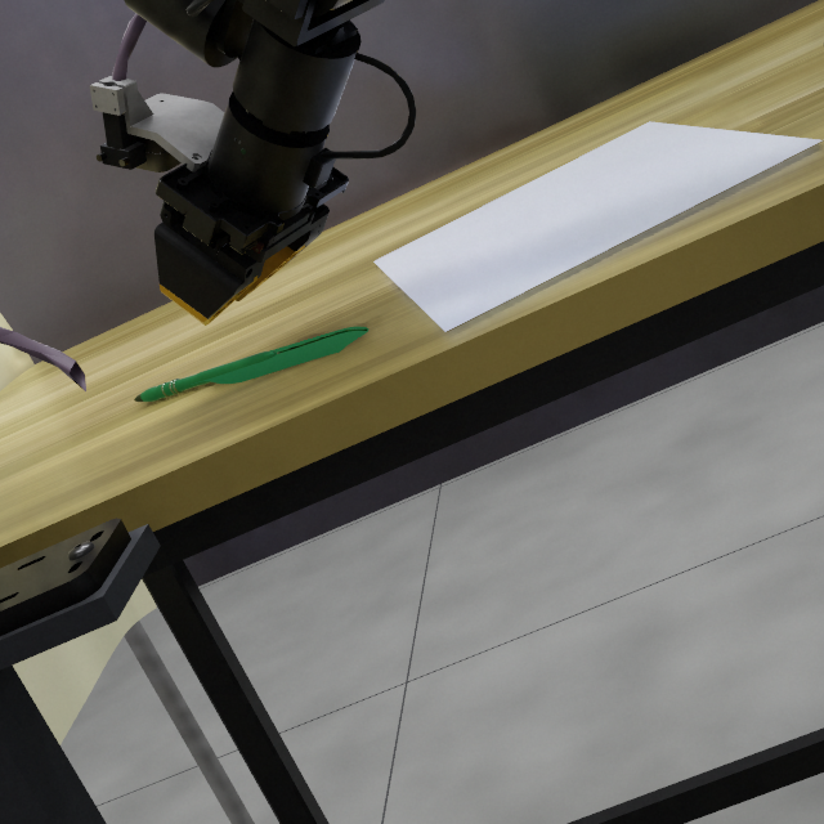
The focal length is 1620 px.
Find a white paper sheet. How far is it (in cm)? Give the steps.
Position in the image: (621, 186)
Edges: (409, 297), (736, 131)
Size in pixels = sqrt((736 - 409)^2 + (297 - 131)^2) = 367 px
Actual size ≈ 21.3 cm
Distance from the camera = focal length * actual size / size in pixels = 1620 * 21.3 / 367 = 94.0 cm
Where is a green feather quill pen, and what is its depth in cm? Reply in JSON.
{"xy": [249, 366], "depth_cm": 95.6}
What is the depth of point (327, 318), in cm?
100.3
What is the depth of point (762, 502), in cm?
235.6
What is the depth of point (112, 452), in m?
0.93
